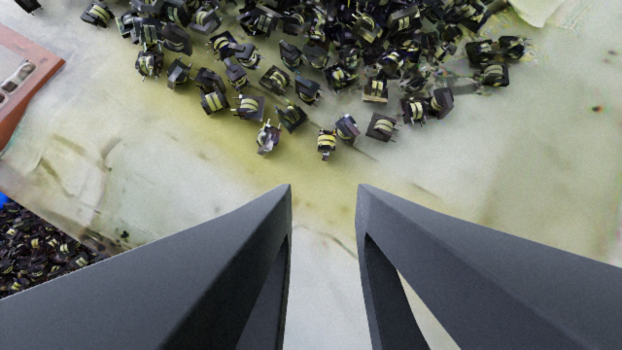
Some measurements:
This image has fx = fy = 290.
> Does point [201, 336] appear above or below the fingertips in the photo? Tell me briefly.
In the photo, point [201, 336] is below the fingertips.
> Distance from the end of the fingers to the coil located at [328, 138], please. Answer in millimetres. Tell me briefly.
85mm from the fingertips.
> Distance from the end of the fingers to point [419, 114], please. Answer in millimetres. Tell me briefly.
119mm from the fingertips.
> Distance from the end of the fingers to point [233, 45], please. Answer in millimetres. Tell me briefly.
132mm from the fingertips.
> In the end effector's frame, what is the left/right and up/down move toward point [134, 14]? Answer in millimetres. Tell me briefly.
It's 121mm left and 51mm up in the gripper's frame.
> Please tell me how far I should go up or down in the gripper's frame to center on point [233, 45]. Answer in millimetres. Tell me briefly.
It's 34mm up.
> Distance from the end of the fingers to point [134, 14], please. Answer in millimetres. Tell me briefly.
200mm from the fingertips.
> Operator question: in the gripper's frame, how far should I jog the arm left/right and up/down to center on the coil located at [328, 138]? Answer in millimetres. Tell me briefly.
Go 6mm right and 12mm down.
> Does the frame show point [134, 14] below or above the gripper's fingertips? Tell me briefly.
In the frame, point [134, 14] is above the gripper's fingertips.
